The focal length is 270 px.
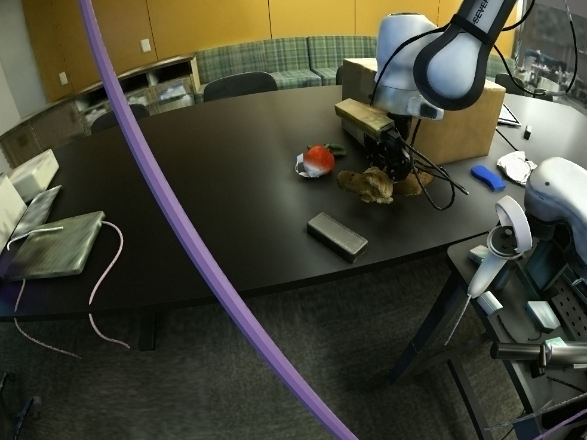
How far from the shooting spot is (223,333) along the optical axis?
45.58 inches

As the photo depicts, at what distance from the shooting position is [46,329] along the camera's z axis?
1.097 meters

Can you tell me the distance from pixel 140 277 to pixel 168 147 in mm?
621

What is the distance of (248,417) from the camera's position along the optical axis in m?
0.874

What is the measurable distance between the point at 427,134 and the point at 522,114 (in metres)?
1.316

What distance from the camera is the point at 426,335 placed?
59.4 centimetres

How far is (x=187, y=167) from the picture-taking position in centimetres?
83.0

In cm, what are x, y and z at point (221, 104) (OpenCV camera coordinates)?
(-36.5, -58.8, 128.2)

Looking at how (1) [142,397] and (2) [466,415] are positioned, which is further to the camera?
(1) [142,397]

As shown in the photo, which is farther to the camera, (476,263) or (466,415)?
(466,415)

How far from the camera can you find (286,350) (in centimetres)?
109.1

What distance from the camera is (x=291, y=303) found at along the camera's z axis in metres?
1.265

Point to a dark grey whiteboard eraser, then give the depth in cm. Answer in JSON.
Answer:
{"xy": [338, 239], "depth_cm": 52.5}

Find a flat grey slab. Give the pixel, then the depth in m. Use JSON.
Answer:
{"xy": [46, 202], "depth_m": 0.743}

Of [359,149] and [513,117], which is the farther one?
[513,117]

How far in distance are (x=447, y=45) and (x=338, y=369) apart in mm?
1128

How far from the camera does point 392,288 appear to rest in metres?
1.284

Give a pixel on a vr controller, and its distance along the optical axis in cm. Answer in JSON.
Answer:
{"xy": [509, 233], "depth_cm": 32.1}

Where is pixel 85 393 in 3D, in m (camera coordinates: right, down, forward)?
(-1.014, 0.840, 0.869)

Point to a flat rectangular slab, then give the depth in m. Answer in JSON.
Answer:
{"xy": [39, 248], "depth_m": 0.555}

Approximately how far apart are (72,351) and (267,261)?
55.13 inches
